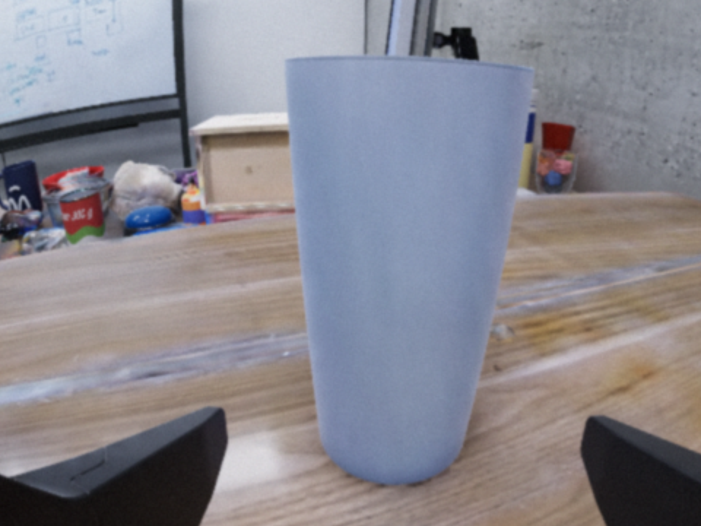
**Question:** Taking the tall bluish cup near [403, 138] as the closer one, how much farther is pixel [282, 135]?
[A] 25.7 centimeters
[B] 80.0 centimeters
[C] 141.3 centimeters
[D] 45.3 centimeters
**Answer:** [D] 45.3 centimeters

**Question:** Which is closer: pixel [472, 65], pixel [333, 273]?
[A] pixel [333, 273]
[B] pixel [472, 65]
**Answer:** [B] pixel [472, 65]

**Question:** Find the distance between pixel [292, 459] and the camera.
[A] 11.2 centimeters
[B] 40.0 centimeters
[C] 21.1 centimeters
[D] 75.7 centimeters
**Answer:** [C] 21.1 centimeters

**Question:** Need to know how much deeper pixel [152, 246] is than pixel [606, 355].
[A] 18.2 centimeters
[B] 57.8 centimeters
[C] 10.2 centimeters
[D] 32.4 centimeters
**Answer:** [A] 18.2 centimeters

**Question:** Checking: how far is pixel [646, 130] from my camera right now?
[A] 125.3 centimeters
[B] 54.8 centimeters
[C] 82.9 centimeters
**Answer:** [C] 82.9 centimeters

